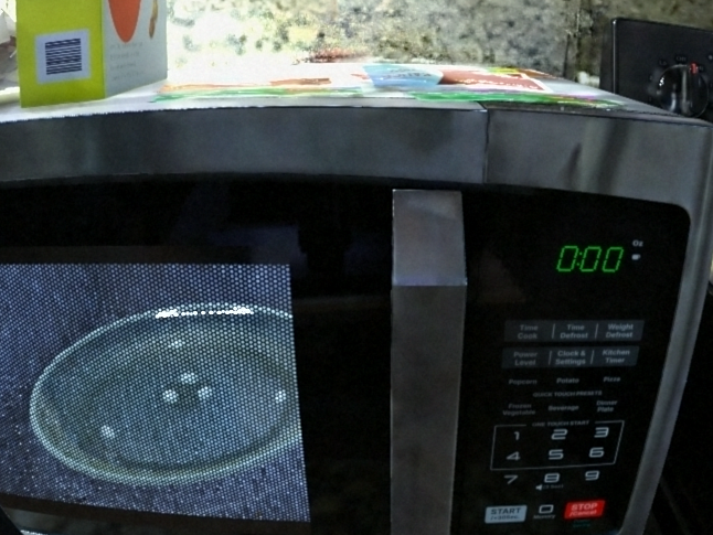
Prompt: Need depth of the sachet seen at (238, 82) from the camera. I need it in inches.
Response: roughly 11.5 in

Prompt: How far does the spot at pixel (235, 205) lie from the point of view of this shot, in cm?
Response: roughly 22.6 cm

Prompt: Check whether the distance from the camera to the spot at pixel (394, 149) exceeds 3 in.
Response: yes

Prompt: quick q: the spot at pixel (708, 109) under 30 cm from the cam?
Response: no

